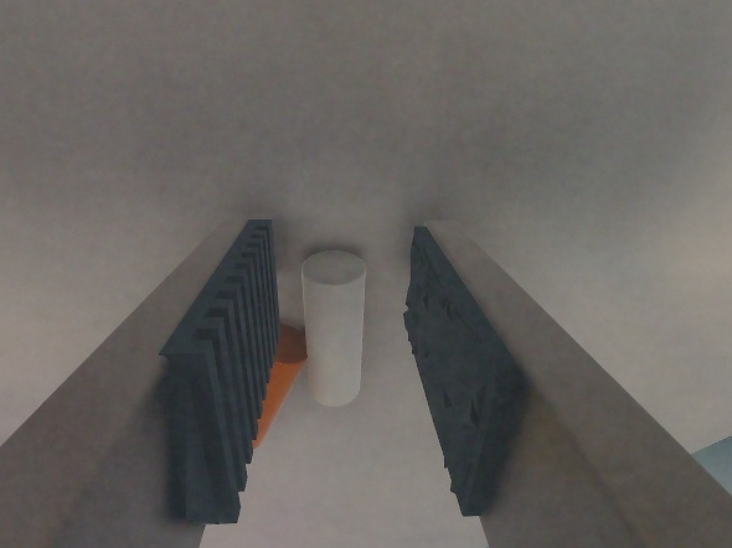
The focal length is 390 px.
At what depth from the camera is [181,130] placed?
76 mm

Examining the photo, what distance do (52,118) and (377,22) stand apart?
2.48 inches

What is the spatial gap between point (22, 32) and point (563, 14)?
3.65 inches

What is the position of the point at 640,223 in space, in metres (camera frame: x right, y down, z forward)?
(0.065, -0.012, 0.095)

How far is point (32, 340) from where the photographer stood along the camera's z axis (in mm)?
103

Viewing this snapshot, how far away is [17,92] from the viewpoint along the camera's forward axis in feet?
0.23

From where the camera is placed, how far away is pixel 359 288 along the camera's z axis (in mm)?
86

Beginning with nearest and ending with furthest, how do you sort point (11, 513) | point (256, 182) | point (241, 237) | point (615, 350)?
1. point (11, 513)
2. point (241, 237)
3. point (256, 182)
4. point (615, 350)

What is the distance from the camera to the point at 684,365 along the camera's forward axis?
0.12 m

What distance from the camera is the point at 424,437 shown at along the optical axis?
138mm

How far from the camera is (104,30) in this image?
0.07 m

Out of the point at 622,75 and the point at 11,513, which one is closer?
the point at 11,513

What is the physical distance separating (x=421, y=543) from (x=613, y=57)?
0.673ft

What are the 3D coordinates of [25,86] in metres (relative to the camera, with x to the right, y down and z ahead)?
(-0.061, -0.034, 0.070)

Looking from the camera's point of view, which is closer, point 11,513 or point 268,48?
point 11,513

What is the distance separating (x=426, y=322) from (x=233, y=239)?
3.3 centimetres

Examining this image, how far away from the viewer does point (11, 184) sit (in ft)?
0.26
